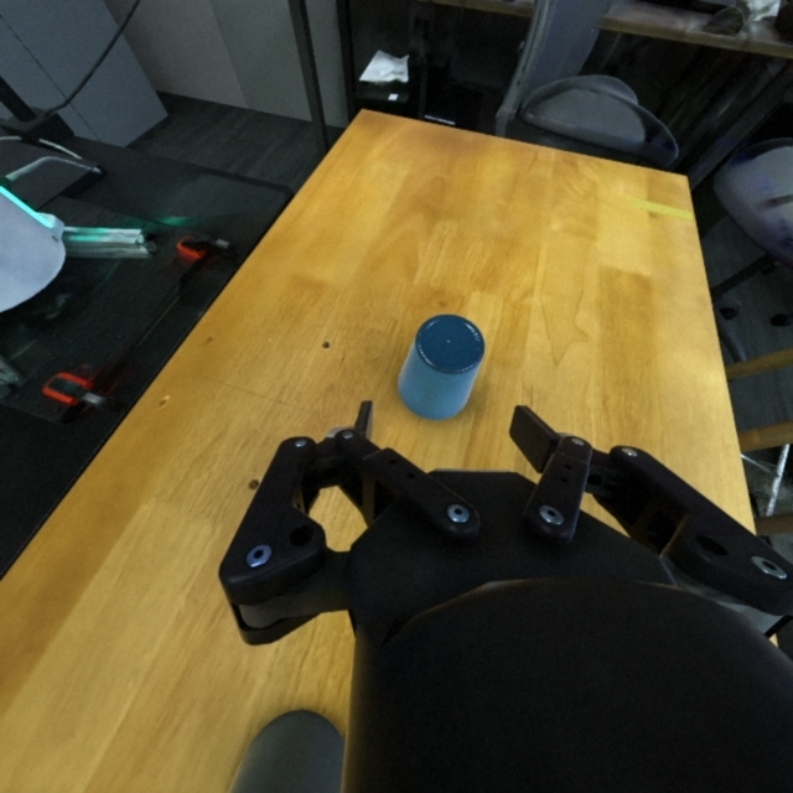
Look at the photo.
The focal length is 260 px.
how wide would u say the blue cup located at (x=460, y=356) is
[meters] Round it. 0.06 m
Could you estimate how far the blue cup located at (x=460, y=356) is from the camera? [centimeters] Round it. 20 cm
